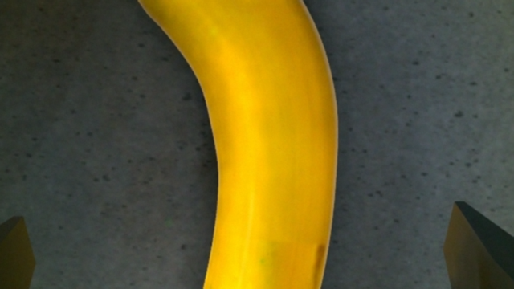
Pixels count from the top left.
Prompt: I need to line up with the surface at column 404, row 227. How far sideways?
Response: Roughly 5.8 cm to the right.

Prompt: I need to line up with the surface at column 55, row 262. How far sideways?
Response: Roughly 7.0 cm to the left.

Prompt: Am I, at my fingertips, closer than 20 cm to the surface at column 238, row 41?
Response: yes

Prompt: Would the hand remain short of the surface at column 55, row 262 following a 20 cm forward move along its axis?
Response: no

